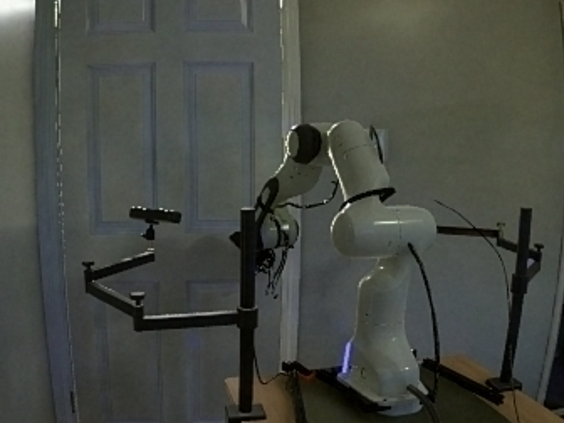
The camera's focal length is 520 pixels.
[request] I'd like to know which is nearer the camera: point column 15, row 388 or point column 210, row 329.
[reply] point column 15, row 388
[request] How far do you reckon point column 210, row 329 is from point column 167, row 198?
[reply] 0.52 meters
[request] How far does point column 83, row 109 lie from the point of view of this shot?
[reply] 1.72 meters
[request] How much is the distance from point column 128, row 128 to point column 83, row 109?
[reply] 0.18 meters
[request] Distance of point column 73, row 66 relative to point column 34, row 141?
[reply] 0.31 meters
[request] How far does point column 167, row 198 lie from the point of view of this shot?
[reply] 1.81 meters
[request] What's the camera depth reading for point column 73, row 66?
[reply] 1.69 meters
